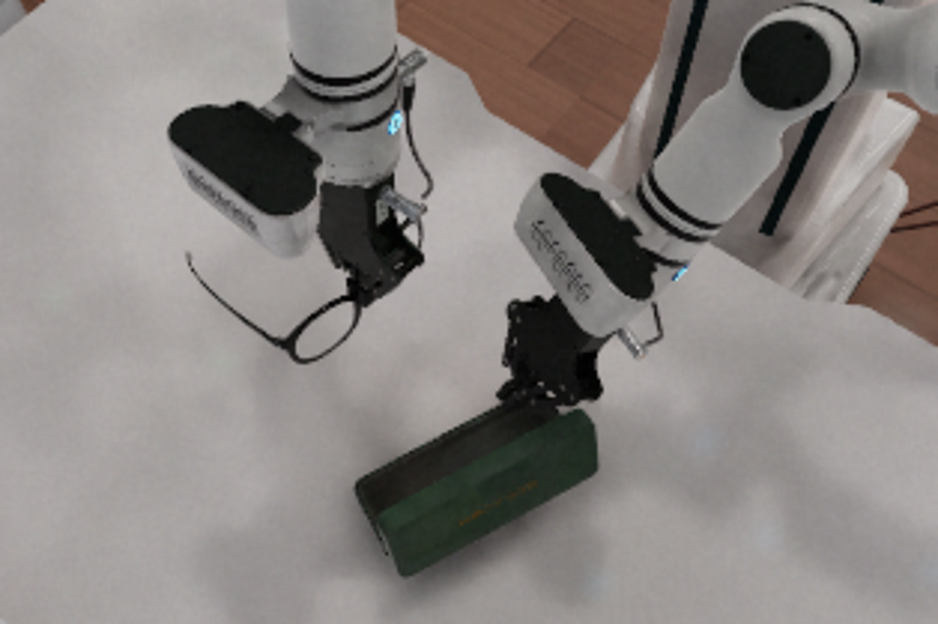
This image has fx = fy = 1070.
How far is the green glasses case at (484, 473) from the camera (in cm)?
71.0
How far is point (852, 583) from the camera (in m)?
0.744
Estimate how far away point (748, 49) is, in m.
0.569
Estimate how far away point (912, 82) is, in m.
0.541
